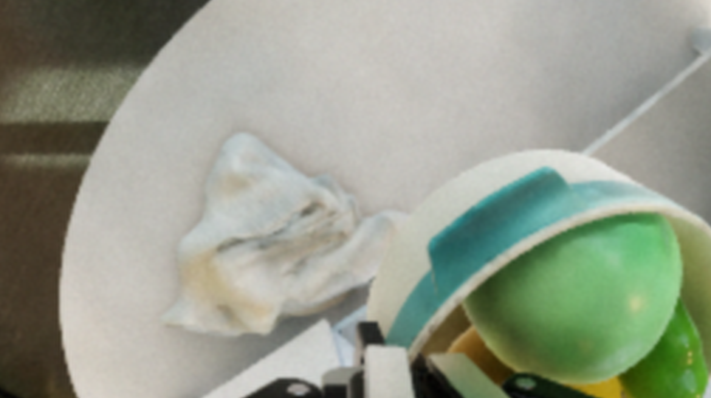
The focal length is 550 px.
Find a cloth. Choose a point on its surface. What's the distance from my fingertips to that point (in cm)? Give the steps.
Where the fingertips would meet: at (378, 351), depth ~ 17.1 cm
Cloth: at (286, 215), depth ~ 39.9 cm
Ahead = object depth - fingertip depth = 39.9 - 17.1 = 22.8 cm
Right of the fingertips ~ -3.0 cm
Down from the fingertips ~ -5.2 cm
Distance = sqrt(ahead**2 + right**2 + down**2) = sqrt(22.8**2 + (-3.0)**2 + (-5.2)**2) = 23.6 cm
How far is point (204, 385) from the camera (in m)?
0.57
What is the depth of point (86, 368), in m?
0.55
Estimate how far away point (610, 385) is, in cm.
15.3
